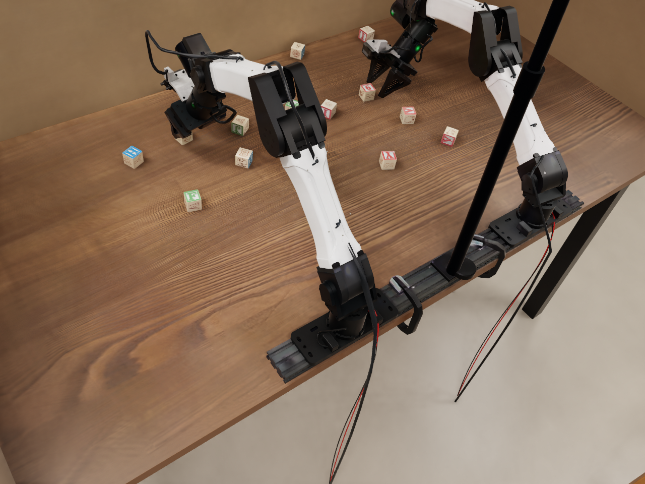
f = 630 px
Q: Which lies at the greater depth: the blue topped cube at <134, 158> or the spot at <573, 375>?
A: The spot at <573, 375>
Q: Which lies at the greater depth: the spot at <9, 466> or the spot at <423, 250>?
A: The spot at <423, 250>
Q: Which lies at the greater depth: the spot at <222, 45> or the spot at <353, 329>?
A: The spot at <222, 45>
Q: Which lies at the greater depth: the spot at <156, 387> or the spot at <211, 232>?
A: The spot at <211, 232>
